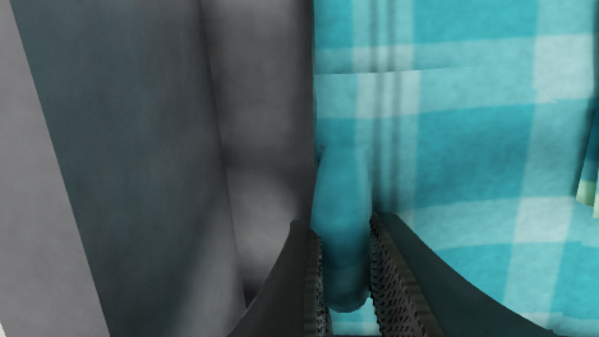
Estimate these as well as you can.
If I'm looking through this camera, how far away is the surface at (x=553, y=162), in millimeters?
About 123 millimeters
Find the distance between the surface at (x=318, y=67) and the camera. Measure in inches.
About 4.7 inches
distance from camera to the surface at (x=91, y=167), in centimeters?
About 8.8 centimeters
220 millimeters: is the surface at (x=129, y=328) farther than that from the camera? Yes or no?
No
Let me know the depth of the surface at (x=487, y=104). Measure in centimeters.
About 11.6 centimeters
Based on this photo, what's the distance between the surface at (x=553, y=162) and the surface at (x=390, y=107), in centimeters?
About 4.5 centimeters
